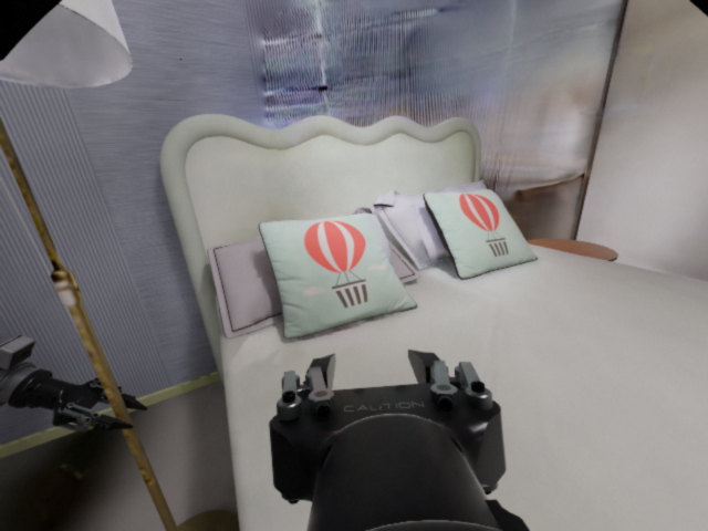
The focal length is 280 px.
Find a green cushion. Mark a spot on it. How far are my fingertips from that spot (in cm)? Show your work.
Where the fingertips would meet: pixel (371, 355), depth ~ 22.7 cm
Green cushion: pixel (467, 219), depth ~ 115.8 cm
Forward = object depth - fingertip depth = 115.8 - 22.7 = 93.1 cm
Right of the fingertips ~ 46.1 cm
Down from the fingertips ~ -26.6 cm
Total distance = sqrt(forward**2 + right**2 + down**2) = sqrt(93.1**2 + 46.1**2 + (-26.6)**2) = 107.2 cm
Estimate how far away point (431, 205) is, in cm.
121.2
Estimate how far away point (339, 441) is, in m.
0.083
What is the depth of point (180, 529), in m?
0.801
